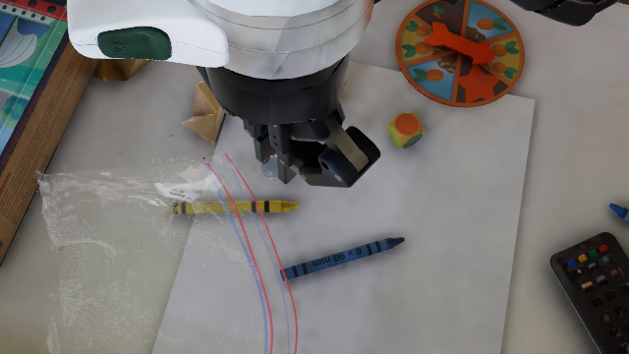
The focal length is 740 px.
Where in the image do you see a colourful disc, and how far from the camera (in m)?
(469,58), 0.555 m

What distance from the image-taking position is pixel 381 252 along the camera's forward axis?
0.50m

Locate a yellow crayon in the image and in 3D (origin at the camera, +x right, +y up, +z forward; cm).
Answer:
(268,206), at (-3.1, -2.0, 50.1)

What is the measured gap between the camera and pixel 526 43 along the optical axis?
0.56m

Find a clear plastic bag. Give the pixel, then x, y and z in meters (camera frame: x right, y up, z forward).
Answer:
(152, 227), at (-0.096, -0.030, 0.442)

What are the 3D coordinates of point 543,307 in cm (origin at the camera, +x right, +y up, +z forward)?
(15.0, -8.6, 48.9)

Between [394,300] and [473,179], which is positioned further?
[473,179]

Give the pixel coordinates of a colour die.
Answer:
(398, 128)

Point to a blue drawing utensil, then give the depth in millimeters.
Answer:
[377,245], 492 millimeters

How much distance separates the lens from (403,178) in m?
0.52

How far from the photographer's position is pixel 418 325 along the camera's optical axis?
0.48m

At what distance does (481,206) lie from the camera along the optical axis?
0.51 metres

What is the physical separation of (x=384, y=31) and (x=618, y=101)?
0.591 feet

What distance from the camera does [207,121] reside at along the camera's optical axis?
516 mm

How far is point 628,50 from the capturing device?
56.4 cm

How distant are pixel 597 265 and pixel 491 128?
12.1 cm

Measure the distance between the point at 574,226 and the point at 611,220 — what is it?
27 millimetres

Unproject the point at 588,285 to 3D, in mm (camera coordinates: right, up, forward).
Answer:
(175, -69, 475)

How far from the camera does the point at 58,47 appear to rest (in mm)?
485

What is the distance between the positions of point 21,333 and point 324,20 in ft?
1.04

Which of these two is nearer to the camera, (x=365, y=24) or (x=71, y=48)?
(x=365, y=24)

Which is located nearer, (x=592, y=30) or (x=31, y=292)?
(x=31, y=292)
